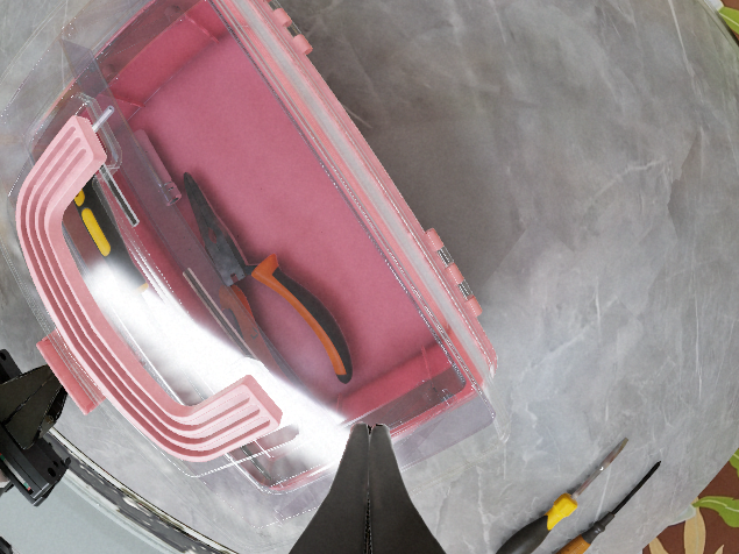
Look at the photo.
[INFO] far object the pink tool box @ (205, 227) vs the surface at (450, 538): the surface at (450, 538)
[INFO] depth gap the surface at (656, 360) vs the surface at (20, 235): 149 mm
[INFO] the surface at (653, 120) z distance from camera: 207 mm
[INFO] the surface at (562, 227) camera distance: 227 mm
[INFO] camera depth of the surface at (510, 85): 208 mm
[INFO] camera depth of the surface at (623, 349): 247 mm
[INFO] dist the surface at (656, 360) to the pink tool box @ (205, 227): 337 mm
